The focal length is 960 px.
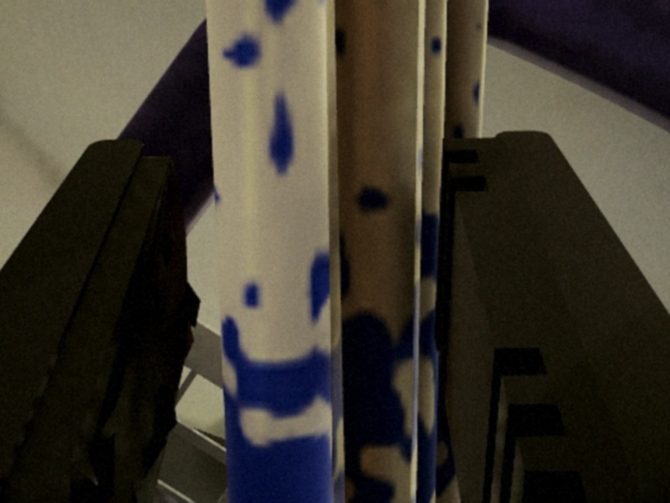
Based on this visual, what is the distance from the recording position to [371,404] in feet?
0.236

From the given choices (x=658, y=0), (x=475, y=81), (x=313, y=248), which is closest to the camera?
(x=313, y=248)

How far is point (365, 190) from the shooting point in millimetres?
68

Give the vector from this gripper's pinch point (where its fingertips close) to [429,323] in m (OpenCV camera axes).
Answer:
(0.009, 0.007, 0.010)

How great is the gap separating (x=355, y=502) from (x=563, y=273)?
0.032 m

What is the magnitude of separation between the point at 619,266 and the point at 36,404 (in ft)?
0.097

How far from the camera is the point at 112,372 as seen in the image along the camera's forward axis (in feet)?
0.154

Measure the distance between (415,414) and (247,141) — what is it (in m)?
0.030

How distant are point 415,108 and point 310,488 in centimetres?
2.7

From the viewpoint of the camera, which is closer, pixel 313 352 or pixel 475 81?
pixel 313 352

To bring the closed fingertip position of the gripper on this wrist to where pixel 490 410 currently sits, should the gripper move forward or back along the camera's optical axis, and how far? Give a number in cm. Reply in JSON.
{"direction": "back", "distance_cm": 2.3}

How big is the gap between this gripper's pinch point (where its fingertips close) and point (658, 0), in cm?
5.9

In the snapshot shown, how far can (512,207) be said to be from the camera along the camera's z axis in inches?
2.19

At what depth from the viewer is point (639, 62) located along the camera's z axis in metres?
0.108

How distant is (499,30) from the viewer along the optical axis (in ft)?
0.361

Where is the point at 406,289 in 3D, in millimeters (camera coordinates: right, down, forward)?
(5, 3, 71)

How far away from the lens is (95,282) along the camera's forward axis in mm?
50

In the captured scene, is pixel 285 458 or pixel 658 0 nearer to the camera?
pixel 285 458

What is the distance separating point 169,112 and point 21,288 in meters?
0.066

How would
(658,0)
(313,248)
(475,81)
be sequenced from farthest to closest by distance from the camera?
(658,0) > (475,81) > (313,248)

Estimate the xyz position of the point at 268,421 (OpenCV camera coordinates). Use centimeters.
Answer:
(-0.4, 1.0, 5.9)

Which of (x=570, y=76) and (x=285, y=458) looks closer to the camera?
(x=285, y=458)

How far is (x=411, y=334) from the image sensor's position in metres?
0.072

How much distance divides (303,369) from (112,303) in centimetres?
1.4

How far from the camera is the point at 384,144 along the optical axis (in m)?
0.068

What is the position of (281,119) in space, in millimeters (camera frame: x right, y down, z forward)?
(-3, -7, 55)
